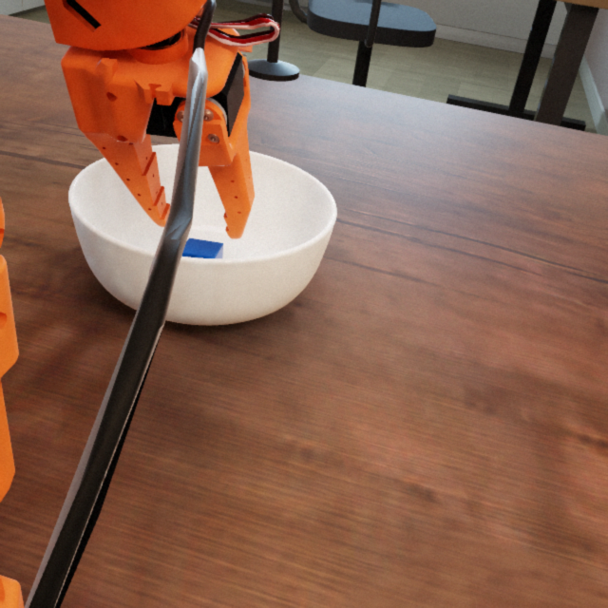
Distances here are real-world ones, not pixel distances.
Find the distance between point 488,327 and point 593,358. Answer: roughly 56 millimeters
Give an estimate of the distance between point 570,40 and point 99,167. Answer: Just about 1838 millimeters.
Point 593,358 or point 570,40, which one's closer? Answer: Point 593,358.
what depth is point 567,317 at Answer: That's 401 millimeters.
